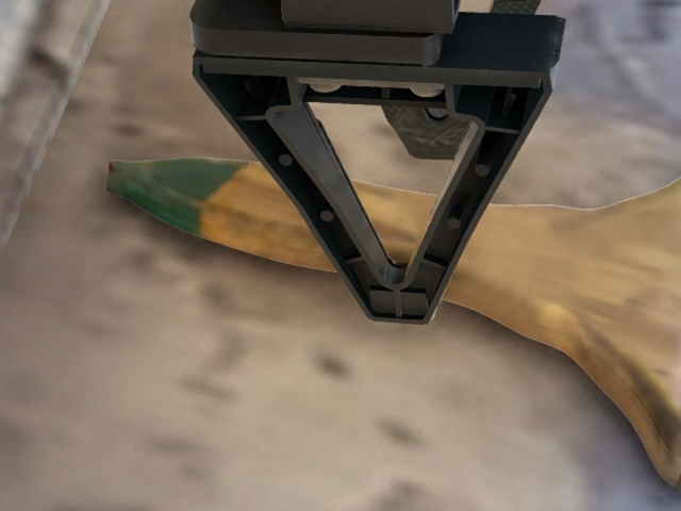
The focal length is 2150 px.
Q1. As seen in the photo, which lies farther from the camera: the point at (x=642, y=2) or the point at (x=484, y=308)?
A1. the point at (x=642, y=2)

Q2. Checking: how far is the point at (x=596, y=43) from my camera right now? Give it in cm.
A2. about 57.2 centimetres

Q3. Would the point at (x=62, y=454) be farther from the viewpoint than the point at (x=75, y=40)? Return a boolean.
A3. false

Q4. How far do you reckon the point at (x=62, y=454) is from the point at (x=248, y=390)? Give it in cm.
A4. about 4.4 centimetres

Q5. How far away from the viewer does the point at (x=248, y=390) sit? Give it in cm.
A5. about 44.5 centimetres

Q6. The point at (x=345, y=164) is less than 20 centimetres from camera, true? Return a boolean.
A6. false

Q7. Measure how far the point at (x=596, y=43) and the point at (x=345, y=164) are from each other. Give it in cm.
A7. about 9.7 centimetres

